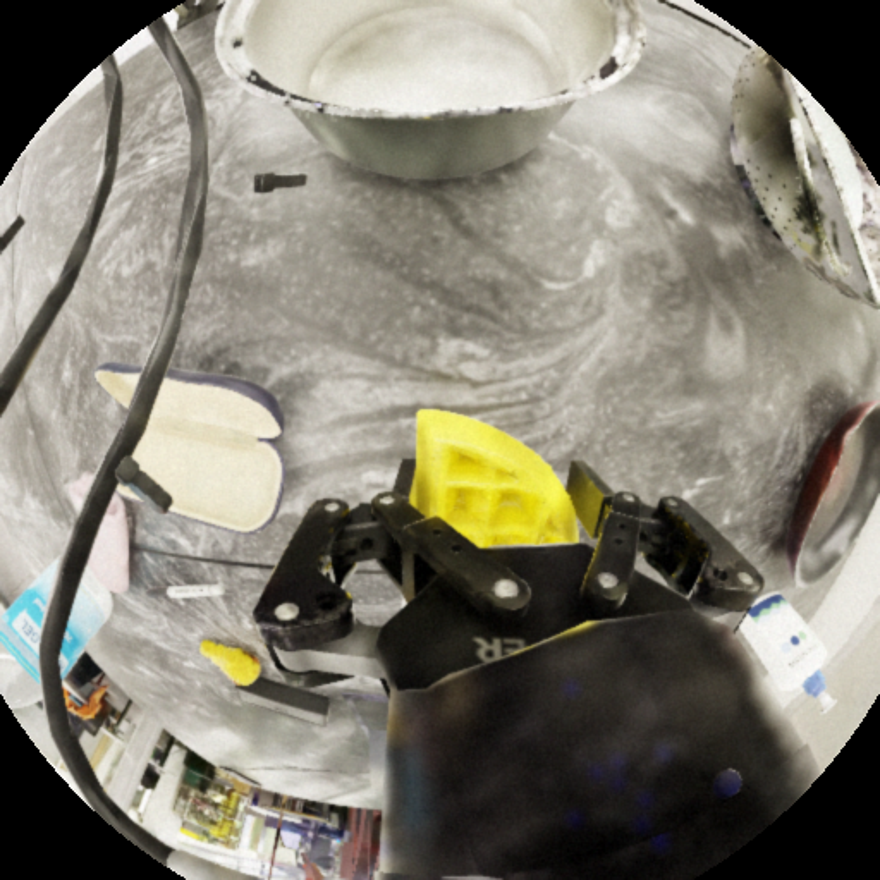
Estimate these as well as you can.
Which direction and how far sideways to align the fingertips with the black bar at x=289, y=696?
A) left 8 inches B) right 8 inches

A

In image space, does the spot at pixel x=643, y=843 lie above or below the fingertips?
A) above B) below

B

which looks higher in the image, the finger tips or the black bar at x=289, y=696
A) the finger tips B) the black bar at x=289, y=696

A

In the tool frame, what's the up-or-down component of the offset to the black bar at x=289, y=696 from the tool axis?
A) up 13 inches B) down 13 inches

B

